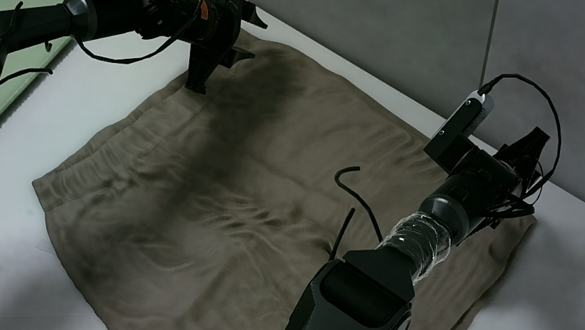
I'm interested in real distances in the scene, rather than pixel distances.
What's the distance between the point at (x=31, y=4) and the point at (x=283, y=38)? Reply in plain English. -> Somewhere around 1.1 ft.
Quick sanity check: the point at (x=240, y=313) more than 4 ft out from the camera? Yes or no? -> Yes
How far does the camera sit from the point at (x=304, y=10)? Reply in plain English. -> It's about 7.7 ft away.
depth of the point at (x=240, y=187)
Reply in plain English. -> Around 7.4 ft.
